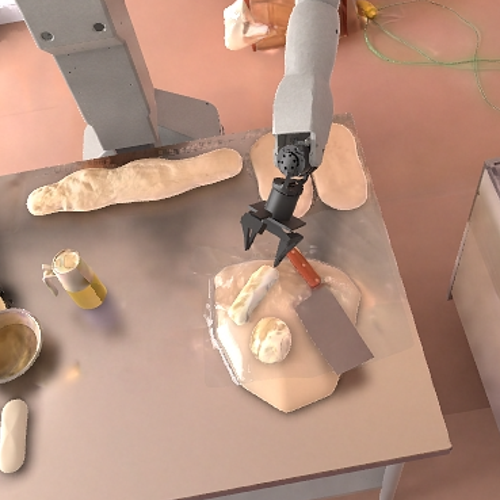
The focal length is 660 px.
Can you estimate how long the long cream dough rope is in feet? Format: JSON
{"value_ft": 1.7}

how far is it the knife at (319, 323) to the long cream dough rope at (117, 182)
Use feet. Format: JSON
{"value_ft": 2.0}

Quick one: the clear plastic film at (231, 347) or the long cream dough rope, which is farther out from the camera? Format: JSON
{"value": "long cream dough rope"}

